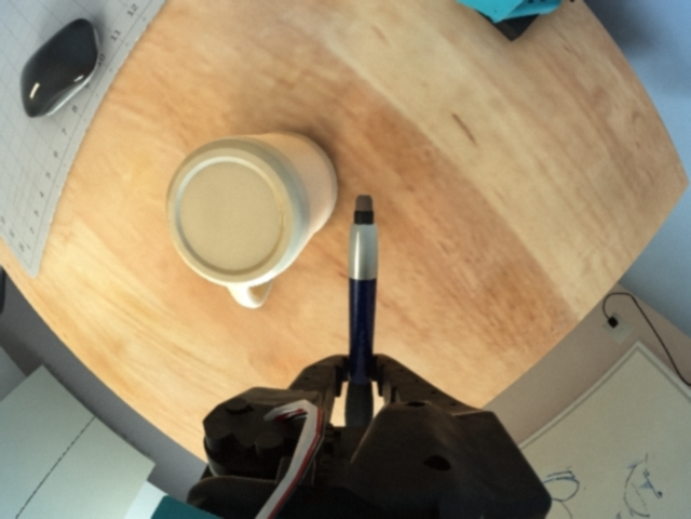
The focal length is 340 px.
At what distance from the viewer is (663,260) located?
501 millimetres

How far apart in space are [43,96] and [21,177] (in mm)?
120

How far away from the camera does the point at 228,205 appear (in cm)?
13.8

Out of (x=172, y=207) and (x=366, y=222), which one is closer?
(x=366, y=222)

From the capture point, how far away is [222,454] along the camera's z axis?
50mm

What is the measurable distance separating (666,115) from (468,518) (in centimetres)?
47.5

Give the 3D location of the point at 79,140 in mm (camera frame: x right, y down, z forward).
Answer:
(-238, -107, 221)

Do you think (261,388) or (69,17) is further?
(69,17)

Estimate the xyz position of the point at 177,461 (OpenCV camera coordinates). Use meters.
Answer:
(-0.956, 1.146, 1.506)

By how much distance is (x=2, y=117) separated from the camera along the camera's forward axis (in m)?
0.212

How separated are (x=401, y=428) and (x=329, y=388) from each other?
0.052 metres

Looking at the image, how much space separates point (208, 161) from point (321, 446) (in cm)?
11.8

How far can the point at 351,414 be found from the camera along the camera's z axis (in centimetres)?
13.3

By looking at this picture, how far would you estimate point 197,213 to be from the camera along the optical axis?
14.0cm

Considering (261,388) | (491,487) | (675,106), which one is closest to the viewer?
(491,487)

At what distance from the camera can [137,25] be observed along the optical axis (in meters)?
0.187

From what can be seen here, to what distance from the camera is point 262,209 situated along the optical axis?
137mm
